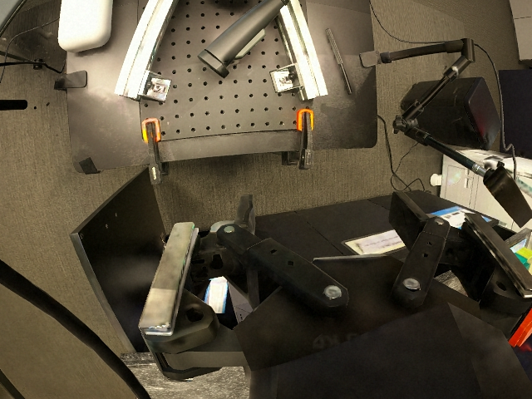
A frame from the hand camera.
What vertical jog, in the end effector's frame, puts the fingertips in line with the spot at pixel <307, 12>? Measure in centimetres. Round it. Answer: Up: 21 cm.
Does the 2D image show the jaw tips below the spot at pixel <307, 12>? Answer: Yes.
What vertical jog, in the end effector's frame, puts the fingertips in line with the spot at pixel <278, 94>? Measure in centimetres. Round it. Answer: Up: 5 cm.
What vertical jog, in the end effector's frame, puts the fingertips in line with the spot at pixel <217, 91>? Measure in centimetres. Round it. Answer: Up: 5 cm.
